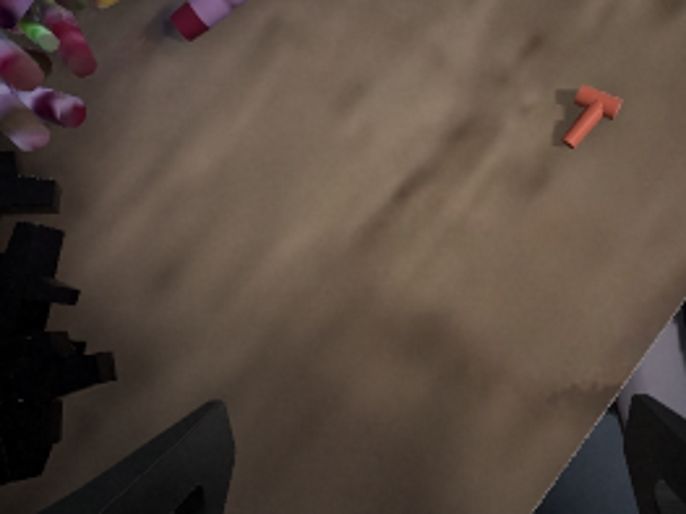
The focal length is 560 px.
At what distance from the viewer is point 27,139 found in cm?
18.6

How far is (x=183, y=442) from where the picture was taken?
0.306 feet

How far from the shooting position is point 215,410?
0.11 m

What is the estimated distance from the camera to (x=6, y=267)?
193 millimetres

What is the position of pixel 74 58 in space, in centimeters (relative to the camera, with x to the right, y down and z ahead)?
(-8.9, -6.9, 20.4)

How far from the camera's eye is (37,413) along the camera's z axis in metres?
0.17

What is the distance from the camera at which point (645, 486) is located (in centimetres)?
9.3

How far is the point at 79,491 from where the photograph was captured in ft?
0.26

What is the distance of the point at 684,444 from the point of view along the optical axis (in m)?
0.08

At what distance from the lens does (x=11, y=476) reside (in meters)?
0.18
